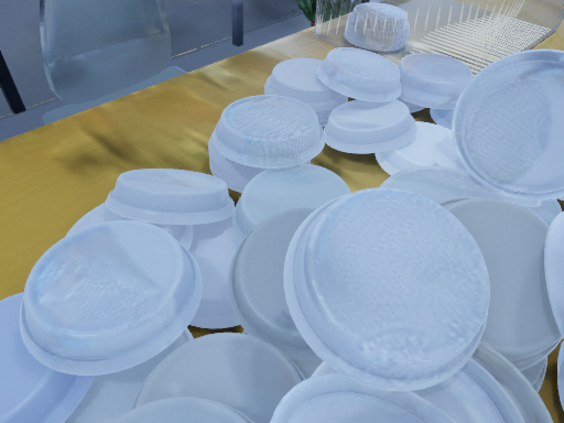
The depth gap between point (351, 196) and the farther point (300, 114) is 13.4 centimeters.
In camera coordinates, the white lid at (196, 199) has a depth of 24.4 centimeters.
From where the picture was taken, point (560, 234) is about 16.2 centimeters away.
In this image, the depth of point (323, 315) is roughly 14.3 centimeters.
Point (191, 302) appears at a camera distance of 19.2 centimeters.
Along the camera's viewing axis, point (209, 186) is 26.7 centimeters out.
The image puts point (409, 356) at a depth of 13.7 centimeters.
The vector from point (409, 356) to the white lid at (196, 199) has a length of 15.3 centimeters.
